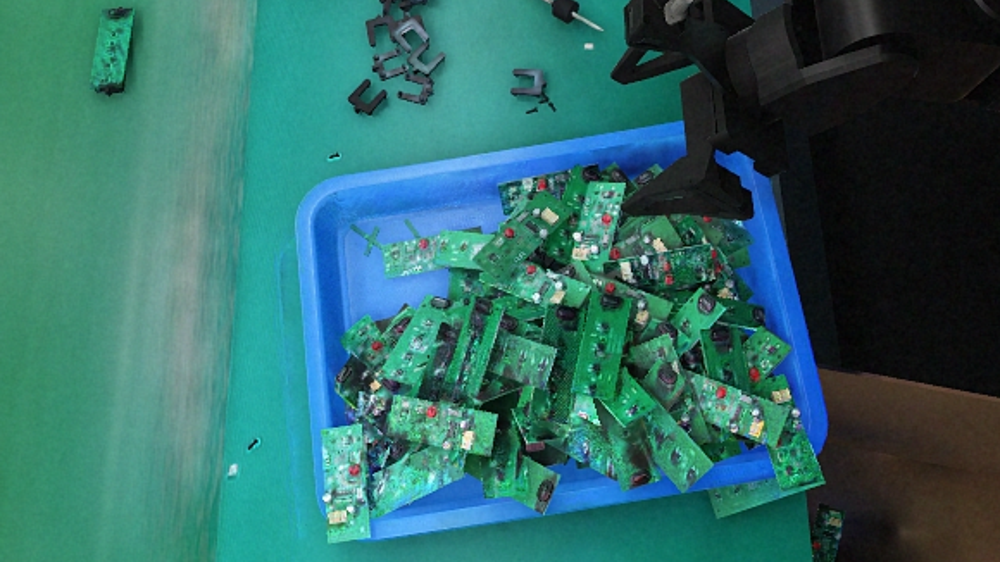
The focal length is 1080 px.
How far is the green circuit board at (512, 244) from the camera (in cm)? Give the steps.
Real size ≈ 7.3 cm
Edge pixels: (486, 271), (557, 199)
Size in the image = √((557 − 486)² + (271 − 199)²) = 101 px
Depth = focal length × real size ÷ size in the image = 1080 × 7.3 ÷ 101 = 78.1 cm
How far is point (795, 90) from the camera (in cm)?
59.1
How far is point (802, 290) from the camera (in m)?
1.422
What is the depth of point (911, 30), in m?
0.563
